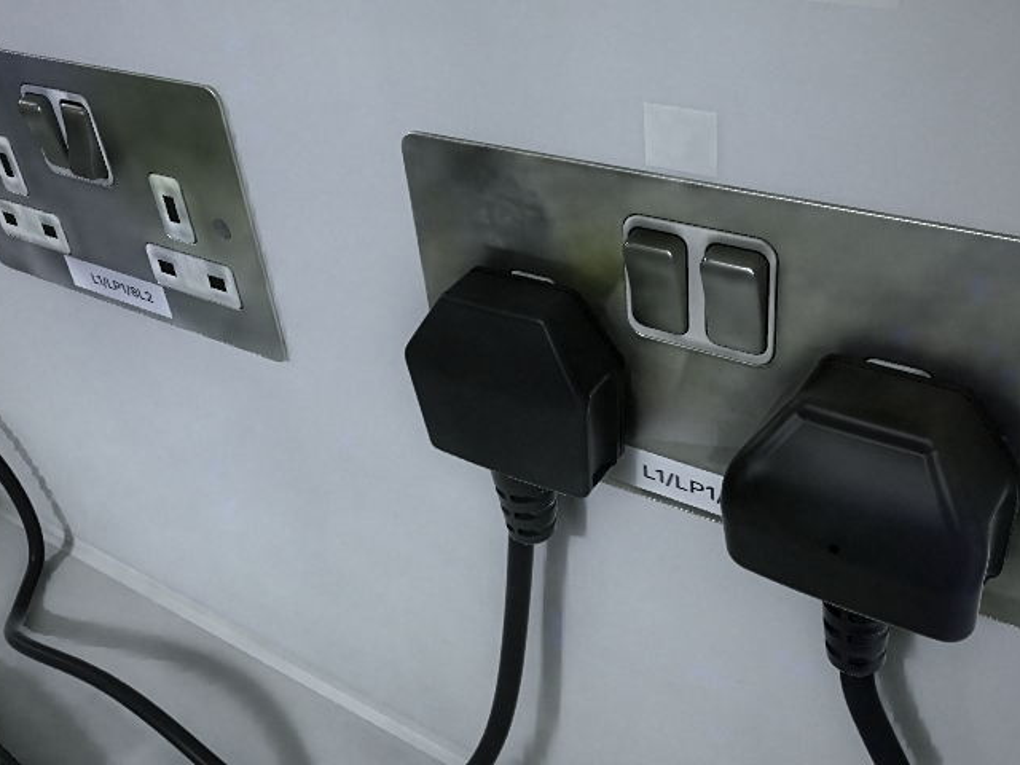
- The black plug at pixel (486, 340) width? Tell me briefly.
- Looks like 0.056 m.
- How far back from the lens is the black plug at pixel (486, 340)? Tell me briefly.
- It's 0.253 m away.
